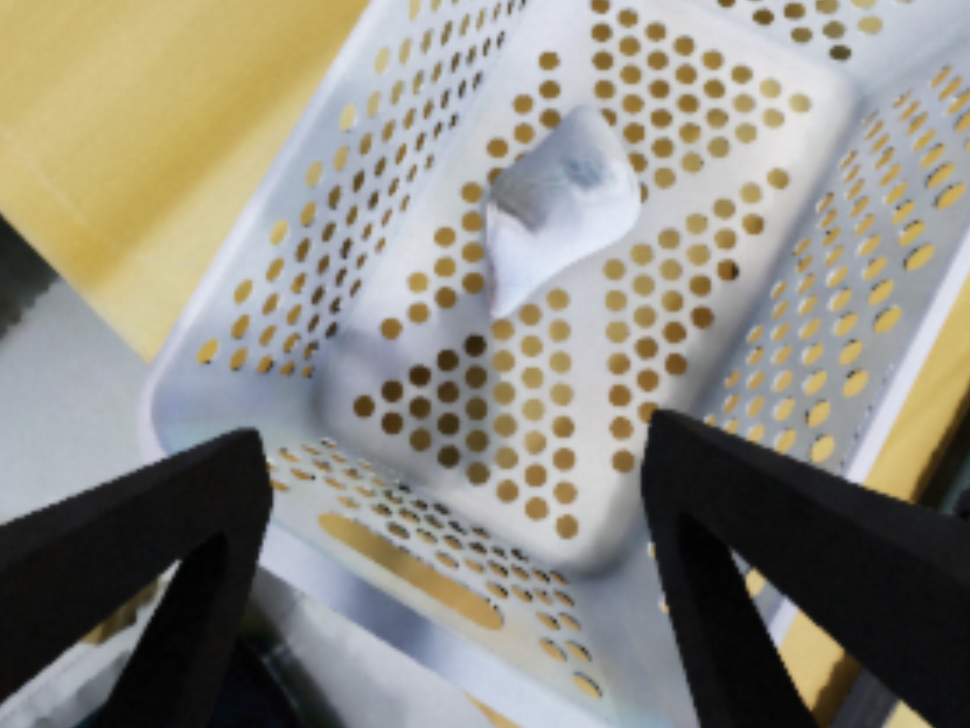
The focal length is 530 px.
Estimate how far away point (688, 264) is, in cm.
22.7
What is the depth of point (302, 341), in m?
0.202
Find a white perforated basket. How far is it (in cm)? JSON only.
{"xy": [502, 670], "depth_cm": 13.3}
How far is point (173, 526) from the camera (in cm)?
5.5
